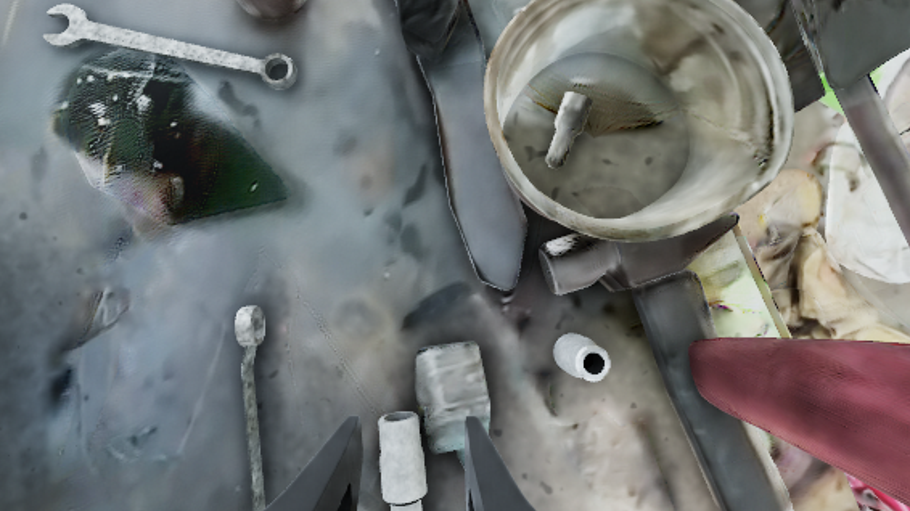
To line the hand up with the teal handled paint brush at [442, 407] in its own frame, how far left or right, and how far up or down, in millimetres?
8 millimetres to the right, 83 millimetres down

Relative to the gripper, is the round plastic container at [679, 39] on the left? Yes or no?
no

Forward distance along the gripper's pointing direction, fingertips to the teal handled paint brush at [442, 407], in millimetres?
about 96 millimetres

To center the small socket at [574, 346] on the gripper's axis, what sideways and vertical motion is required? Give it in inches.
2.9 inches to the right, 1.9 inches down

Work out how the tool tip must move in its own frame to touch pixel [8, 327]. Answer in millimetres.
234 millimetres to the left, 55 millimetres down, 127 millimetres forward

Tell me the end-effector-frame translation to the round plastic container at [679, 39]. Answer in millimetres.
111 millimetres to the right, 94 millimetres up, 125 millimetres forward

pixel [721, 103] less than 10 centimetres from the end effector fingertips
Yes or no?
no

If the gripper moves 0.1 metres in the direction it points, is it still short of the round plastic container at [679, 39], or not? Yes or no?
yes

